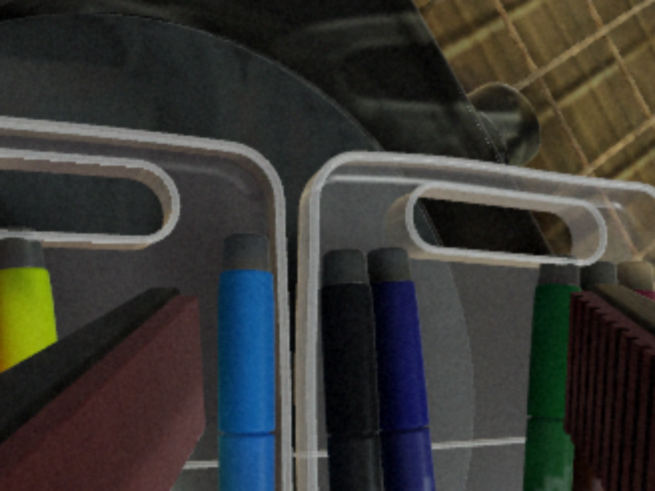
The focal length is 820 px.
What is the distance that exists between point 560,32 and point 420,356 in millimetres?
174

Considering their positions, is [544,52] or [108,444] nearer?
[108,444]

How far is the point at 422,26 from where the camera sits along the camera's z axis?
223 mm

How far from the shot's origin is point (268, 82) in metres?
0.193

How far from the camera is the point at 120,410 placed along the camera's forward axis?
83 millimetres

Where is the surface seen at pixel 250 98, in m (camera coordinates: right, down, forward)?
(-0.017, -0.033, 0.190)

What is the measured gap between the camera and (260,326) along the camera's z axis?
16.7 cm

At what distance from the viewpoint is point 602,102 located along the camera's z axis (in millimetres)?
311

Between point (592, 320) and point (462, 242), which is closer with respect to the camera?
point (592, 320)

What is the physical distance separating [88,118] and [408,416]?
0.302ft

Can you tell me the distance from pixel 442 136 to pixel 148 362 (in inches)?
5.69

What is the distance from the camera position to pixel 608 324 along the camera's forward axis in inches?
3.97

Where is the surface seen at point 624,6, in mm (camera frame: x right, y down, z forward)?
(113, -90, 322)

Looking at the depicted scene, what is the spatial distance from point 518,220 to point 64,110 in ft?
0.395

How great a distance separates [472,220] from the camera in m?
0.223

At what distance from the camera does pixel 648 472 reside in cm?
8.5

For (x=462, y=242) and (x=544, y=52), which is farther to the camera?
(x=544, y=52)
